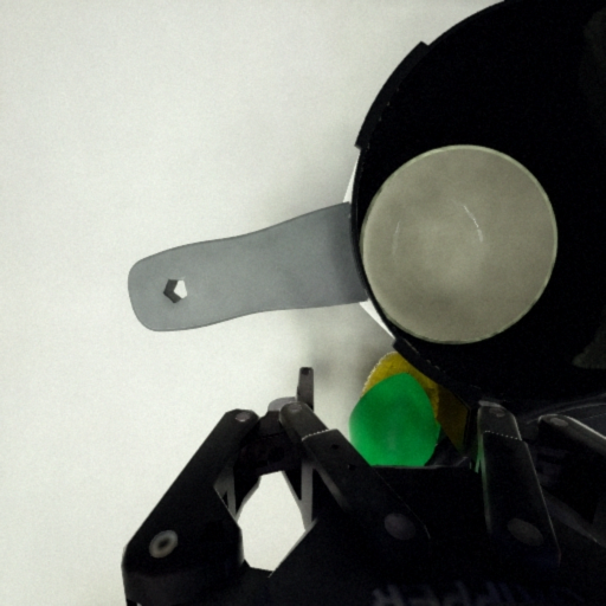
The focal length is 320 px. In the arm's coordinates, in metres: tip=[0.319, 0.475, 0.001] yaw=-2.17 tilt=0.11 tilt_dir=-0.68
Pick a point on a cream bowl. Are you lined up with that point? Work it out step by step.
Cream bowl: pixel (434, 232)
Where the gripper would land: (364, 375)
Gap right in the image ≈ 0.033 m
Gap up in the image ≈ 0.078 m
Image right, in the arm's axes = (cos(yaw), sin(yaw)) = (cos(-2.17), sin(-2.17)) = (-0.564, -0.826)
Image up, in the arm's axes = (-sin(yaw), cos(yaw)) = (0.826, -0.564)
Move = gap right × image right + gap up × image up = 0.033 × (-0.564, -0.826) + 0.078 × (0.826, -0.564) = (0.046, -0.071) m
Target = tip + move = (0.319, 0.475) + (0.046, -0.071) = (0.365, 0.404) m
Distance to move = √(0.046² + (-0.071)²) = 0.085 m
Lined up (within 0.02 m)? 0.085 ≥ 0.02, so no
